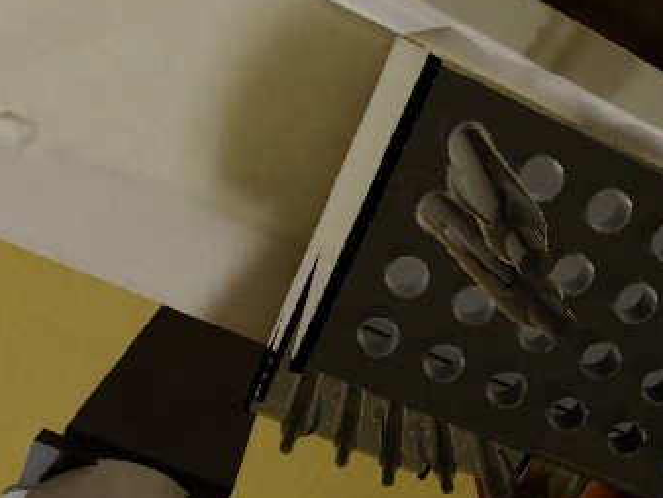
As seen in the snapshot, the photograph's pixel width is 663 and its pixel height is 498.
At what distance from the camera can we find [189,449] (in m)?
0.620

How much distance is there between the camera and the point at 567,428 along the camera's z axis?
209mm

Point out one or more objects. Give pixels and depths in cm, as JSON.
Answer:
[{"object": "slender cylinder", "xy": [526, 226], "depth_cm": 11.2}]

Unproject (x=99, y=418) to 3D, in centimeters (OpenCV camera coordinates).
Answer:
(-19.0, 14.1, 61.0)

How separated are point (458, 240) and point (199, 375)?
25.14 inches

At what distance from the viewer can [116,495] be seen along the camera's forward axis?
0.545 metres

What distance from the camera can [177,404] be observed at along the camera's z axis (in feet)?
2.221

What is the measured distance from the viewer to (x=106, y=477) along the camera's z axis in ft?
1.836

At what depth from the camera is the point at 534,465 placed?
1301 mm

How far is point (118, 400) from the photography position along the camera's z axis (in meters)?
0.645

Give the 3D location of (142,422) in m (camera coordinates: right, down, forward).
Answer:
(-0.161, 0.150, 0.629)

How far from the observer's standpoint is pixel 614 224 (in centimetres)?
19.4
